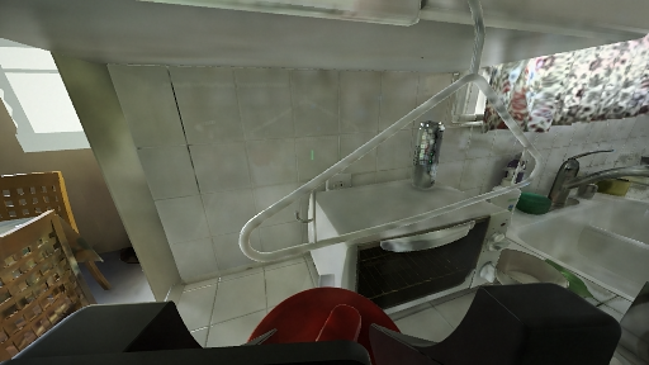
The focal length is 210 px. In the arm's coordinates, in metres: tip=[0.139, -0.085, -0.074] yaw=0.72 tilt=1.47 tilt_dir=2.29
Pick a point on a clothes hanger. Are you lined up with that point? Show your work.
Clothes hanger: at (474, 75)
Where the gripper would land if lowered vertically: (324, 335)
Error right in the image ≈ 0.141 m
Error up in the image ≈ 0.104 m
Image right, in the arm's axes = (cos(yaw), sin(yaw)) = (cos(0.72), sin(0.72)) = (0.752, 0.659)
Image up, in the arm's axes = (-sin(yaw), cos(yaw)) = (-0.659, 0.752)
Move = error right · image right + error up · image up = 0.141 · (0.752, 0.659) + 0.104 · (-0.659, 0.752) = (0.037, 0.171) m
New position = tip + move = (0.139, -0.085) + (0.037, 0.171) = (0.176, 0.086) m
Length of the move = √(0.037² + 0.171²) = 0.175 m
Lined up (within 0.02 m)? 0.175 ≥ 0.02, so no
